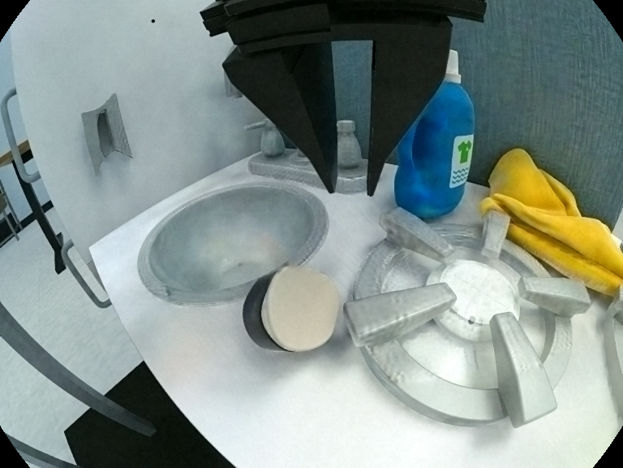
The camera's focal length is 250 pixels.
Query: Depth of the yellow cloth at (559, 211) minus depth of pixel (423, 65)? Measure in metres. Leave out the unit.
Result: 0.076
Query: Camera-wise, pixel (336, 68) or pixel (505, 157), which is closer?
Result: pixel (505, 157)
Query: Is the tap handle at (276, 149) nearer the camera than pixel (508, 76), or is it the reverse?
Result: pixel (508, 76)
Query: Along the viewing direction, how far away is the sink bowl at (208, 248)? Measure in metres. Leave out the unit.
Result: 0.242
Query: the camera and pixel (213, 100) more than 0.1 m apart?
Result: yep
Query: How far is pixel (506, 105) from where the picture was taken? Measure in metres. Leave out the unit.
Result: 0.165
